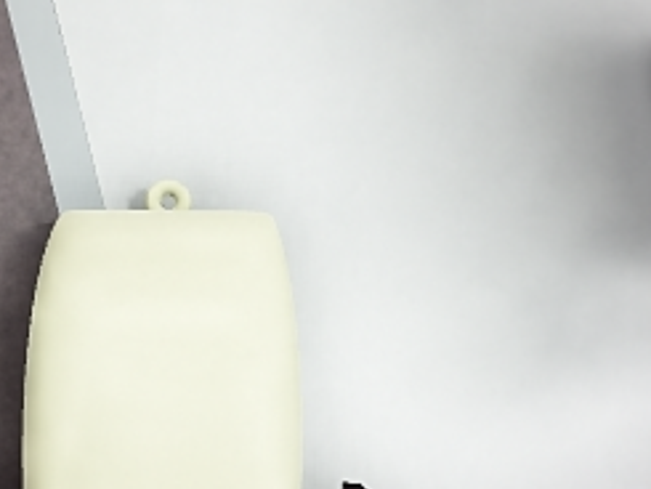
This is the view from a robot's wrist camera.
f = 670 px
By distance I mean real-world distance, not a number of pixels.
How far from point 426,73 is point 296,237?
Approximately 0.038m
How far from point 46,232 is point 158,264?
Approximately 0.041m
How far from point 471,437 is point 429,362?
Approximately 0.015m
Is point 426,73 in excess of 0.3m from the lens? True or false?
False
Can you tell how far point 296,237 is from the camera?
Approximately 0.123m
